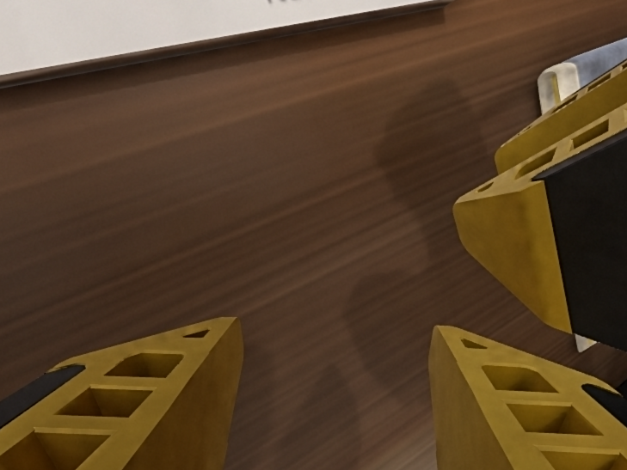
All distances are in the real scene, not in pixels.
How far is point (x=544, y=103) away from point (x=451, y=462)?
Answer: Measured point to point, point (x=544, y=103) and point (x=451, y=462) are 7.7in apart.
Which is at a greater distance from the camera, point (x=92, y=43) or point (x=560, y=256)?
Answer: Between point (x=92, y=43) and point (x=560, y=256), the greater distance from the camera belongs to point (x=92, y=43).
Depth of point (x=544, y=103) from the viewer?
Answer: The range from the camera to point (x=544, y=103) is 7.7in.
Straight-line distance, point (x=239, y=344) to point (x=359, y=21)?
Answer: The actual distance between point (x=239, y=344) and point (x=359, y=21) is close to 5.4in.
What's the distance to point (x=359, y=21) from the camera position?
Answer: From the lens, point (x=359, y=21) is about 6.2in away.
